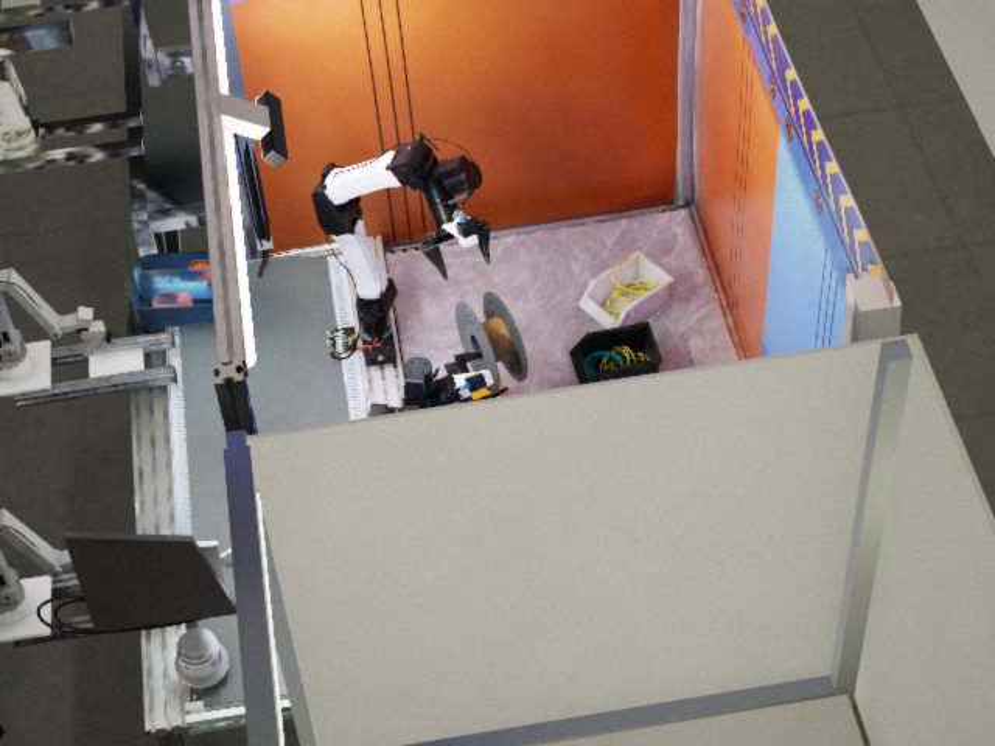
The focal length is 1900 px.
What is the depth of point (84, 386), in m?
4.16
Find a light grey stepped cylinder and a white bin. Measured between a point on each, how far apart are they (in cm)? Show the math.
Light grey stepped cylinder: pixel (202, 648), depth ≈ 360.7 cm
White bin: pixel (605, 286), depth ≈ 426.2 cm
Offset in the image plane ≈ 107.4 cm
Depth offset = 426.2 - 360.7 = 65.5 cm
Distance = sqrt(offset in the image plane^2 + depth offset^2) = sqrt(107.4^2 + 65.5^2) = 125.8 cm
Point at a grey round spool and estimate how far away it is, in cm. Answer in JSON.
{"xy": [506, 336], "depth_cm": 386.4}
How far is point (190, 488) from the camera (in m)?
3.99
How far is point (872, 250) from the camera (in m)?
3.06
